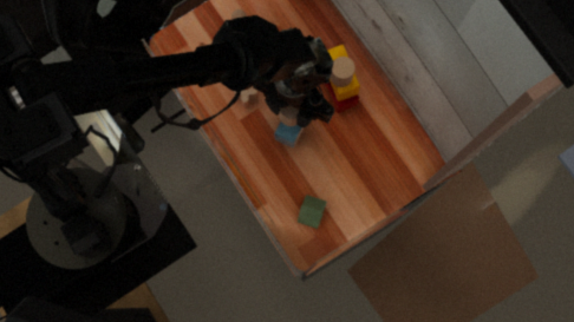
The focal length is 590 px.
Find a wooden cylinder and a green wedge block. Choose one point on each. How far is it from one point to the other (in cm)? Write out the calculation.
Wooden cylinder: pixel (341, 77), depth ~ 71.3 cm
Green wedge block: pixel (314, 205), depth ~ 77.0 cm
Offset across the image ~ 15.6 cm
Depth offset = 77.0 - 71.3 = 5.7 cm
Total distance = sqrt(offset across the image**2 + depth offset**2) = sqrt(15.6**2 + 5.7**2) = 16.6 cm
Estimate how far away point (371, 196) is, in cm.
78.1
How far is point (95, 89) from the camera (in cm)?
41.1
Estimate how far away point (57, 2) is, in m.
0.855
